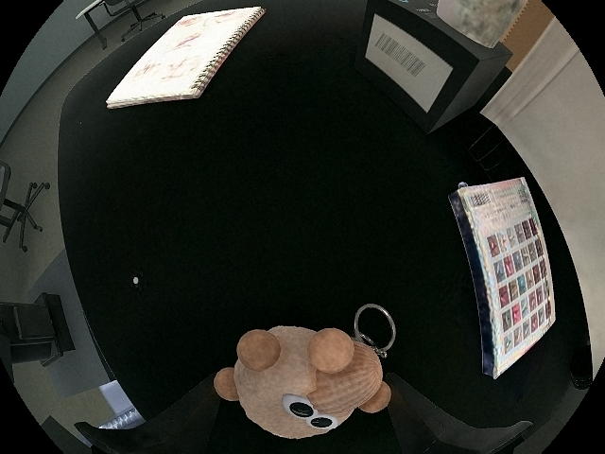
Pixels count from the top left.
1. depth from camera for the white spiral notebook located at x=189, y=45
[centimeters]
That's 19.4 centimeters.
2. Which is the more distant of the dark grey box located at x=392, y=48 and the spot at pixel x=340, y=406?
The dark grey box located at x=392, y=48 sits farther back.
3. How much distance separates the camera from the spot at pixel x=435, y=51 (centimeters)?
10.4 centimeters from the camera.
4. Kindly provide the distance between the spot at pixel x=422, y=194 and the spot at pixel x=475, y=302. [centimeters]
Best guess: 9.3 centimeters.
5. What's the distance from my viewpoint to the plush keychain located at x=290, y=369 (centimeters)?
7.6 centimeters, roughly.
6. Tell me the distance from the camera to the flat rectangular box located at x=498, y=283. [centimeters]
I'd say 11.5 centimeters.
